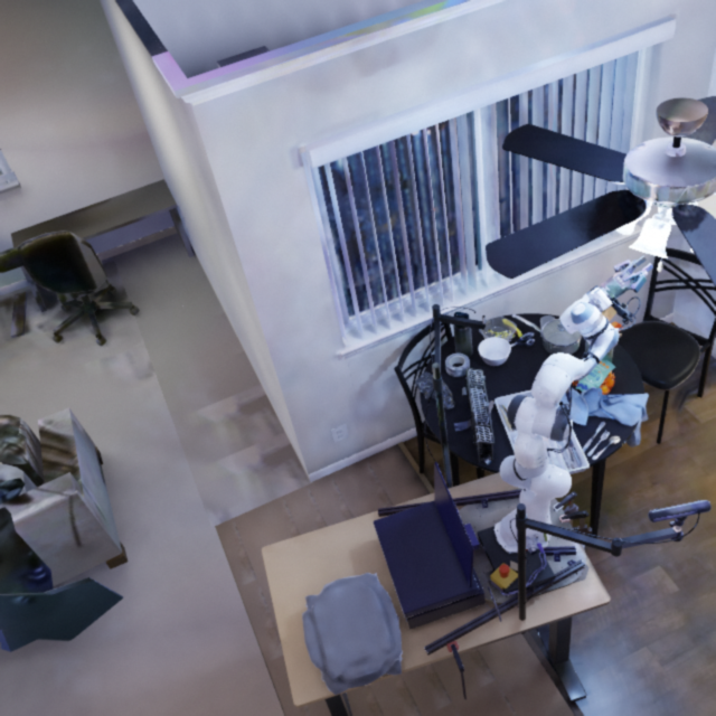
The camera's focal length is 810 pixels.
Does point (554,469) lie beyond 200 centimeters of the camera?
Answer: yes
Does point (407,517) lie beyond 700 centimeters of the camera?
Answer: no
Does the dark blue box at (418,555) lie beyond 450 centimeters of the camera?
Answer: no
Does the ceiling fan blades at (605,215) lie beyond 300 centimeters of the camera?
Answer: no
